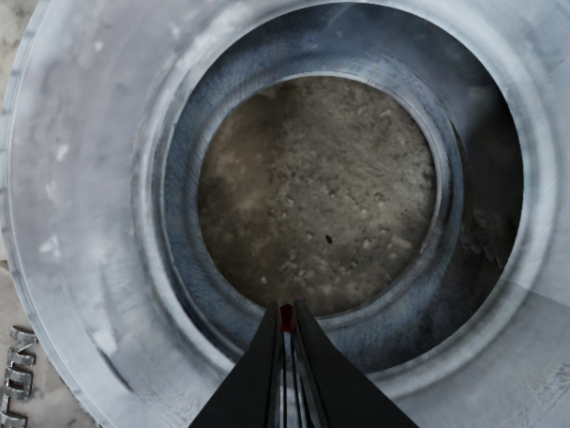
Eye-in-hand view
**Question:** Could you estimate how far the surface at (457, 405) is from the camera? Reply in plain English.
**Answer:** Measured from the camera, the surface at (457, 405) is 182 millimeters away.

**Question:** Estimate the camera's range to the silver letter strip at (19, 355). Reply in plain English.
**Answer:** The silver letter strip at (19, 355) sits 283 millimeters from the camera.

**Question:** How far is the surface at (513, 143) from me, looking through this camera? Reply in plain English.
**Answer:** The camera sees the surface at (513, 143) at a depth of 288 millimeters.

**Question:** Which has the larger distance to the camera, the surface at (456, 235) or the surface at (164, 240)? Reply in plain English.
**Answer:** Given the surface at (456, 235) and the surface at (164, 240), the farther one from the lens is the surface at (456, 235).

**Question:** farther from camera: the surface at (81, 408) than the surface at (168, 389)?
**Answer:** Yes.

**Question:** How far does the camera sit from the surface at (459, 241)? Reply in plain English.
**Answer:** The camera is separated from the surface at (459, 241) by 331 millimeters.

